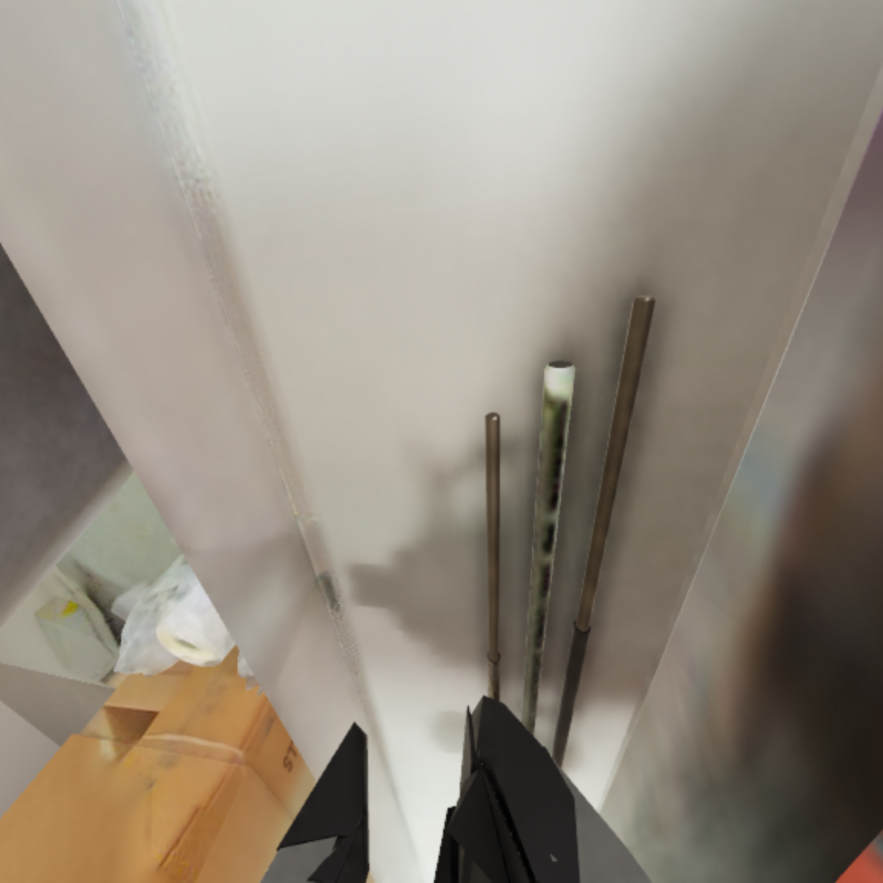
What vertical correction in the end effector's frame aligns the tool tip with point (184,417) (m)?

up: 0.080m

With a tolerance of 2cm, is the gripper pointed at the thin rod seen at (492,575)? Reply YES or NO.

NO

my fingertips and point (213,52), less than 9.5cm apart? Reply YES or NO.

NO

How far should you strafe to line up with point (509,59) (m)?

right: 0.018m

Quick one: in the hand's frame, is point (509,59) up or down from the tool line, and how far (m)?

up: 0.145m

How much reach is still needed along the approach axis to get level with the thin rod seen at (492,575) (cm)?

approx. 3.6cm

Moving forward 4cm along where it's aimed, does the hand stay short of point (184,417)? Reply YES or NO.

NO

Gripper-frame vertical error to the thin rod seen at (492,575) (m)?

up: 0.023m

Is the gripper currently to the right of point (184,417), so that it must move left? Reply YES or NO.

YES

